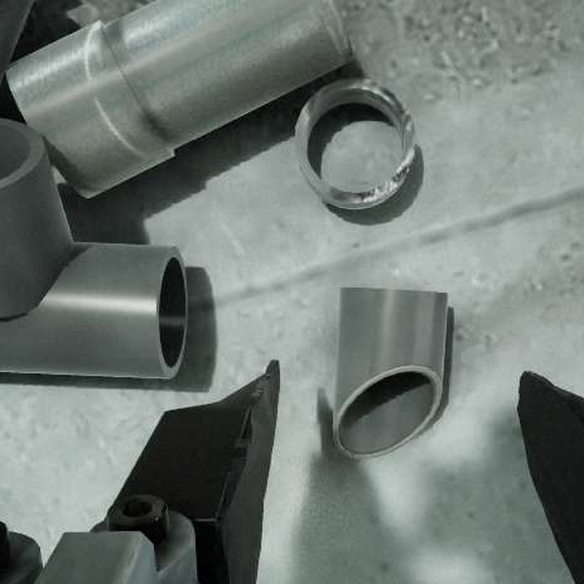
**Quick one: fingertip distance to the grey pipe tee fitting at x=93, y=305?**
5.7 centimetres

**How far is the grey pipe ring from where the fingertips are?**
6.0 centimetres

**Do you know how far the fingertips are from the grey pipe coupler?**
7.2 centimetres

**Does the end effector need a leftward or rightward shift to align with pixel x=174, y=29?**
left

